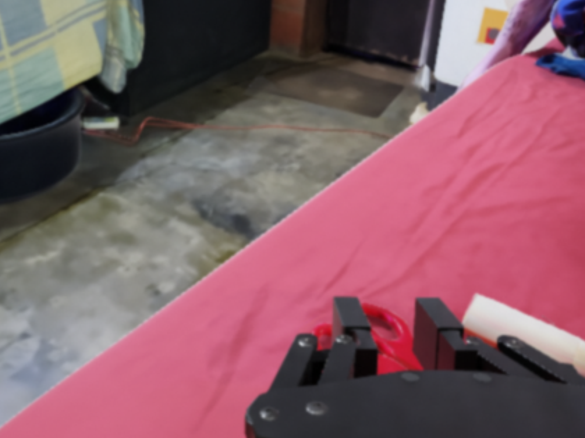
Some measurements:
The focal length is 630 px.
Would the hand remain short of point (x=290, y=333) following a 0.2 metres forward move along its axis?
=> No
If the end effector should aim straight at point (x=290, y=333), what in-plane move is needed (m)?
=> 0.016 metres left, 0.072 metres down
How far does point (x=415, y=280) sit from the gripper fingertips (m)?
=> 0.203 metres
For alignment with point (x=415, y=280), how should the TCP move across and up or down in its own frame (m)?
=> 0.063 metres right, 0.057 metres down
